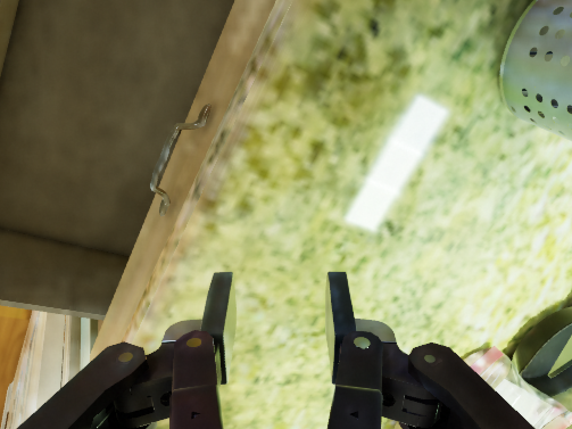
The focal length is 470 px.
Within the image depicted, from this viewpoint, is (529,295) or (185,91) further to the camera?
(185,91)

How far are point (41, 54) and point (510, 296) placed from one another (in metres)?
0.685

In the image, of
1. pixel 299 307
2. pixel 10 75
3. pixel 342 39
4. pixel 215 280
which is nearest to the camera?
pixel 215 280

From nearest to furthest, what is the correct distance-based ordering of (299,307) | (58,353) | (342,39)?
(342,39)
(299,307)
(58,353)

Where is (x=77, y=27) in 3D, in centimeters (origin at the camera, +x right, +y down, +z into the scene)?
(-28.1, -25.1, 64.4)

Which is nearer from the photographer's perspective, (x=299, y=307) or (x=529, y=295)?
(x=299, y=307)

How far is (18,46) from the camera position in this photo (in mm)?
632

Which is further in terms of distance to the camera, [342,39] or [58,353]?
[58,353]

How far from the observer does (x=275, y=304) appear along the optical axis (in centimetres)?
44.5

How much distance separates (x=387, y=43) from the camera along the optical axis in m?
0.353

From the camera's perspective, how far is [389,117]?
1.263ft

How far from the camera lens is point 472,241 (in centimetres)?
49.3

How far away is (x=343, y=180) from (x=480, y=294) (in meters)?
0.258

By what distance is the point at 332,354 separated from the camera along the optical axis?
0.488ft

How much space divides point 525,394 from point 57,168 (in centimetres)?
72.6

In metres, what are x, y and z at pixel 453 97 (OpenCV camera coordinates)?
(0.140, -0.098, 0.396)

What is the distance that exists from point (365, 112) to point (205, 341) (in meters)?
0.282

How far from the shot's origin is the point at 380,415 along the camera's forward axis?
4.14 inches

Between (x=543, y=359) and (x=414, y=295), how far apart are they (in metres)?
0.298

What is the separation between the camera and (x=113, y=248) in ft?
2.689

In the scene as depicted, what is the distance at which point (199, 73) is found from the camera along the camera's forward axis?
72.4 centimetres

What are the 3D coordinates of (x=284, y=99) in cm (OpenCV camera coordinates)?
(-0.1, -8.4, 34.8)
